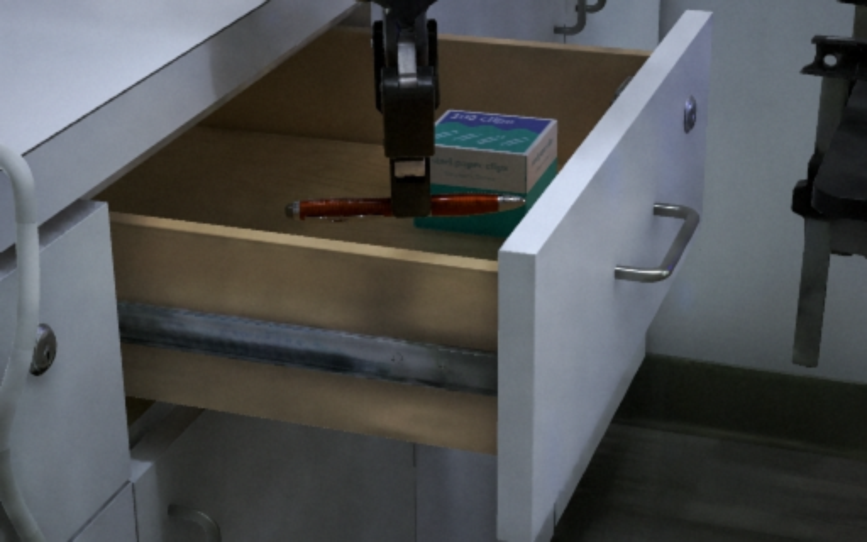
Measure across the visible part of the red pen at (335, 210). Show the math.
Actual size: about 6.0 cm
Edge pixels: (284, 212), (391, 209)
Size in the image = sqrt((391 - 284)^2 + (212 - 209)^2) = 107 px
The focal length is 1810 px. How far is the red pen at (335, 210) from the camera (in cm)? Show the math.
Depth = focal length * actual size / size in the image = 1810 * 6.0 / 107 = 101.5 cm
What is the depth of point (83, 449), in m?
0.91
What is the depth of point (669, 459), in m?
2.31
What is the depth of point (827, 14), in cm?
211.6
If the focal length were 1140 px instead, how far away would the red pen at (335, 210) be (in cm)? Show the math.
Depth = focal length * actual size / size in the image = 1140 * 6.0 / 107 = 63.9 cm
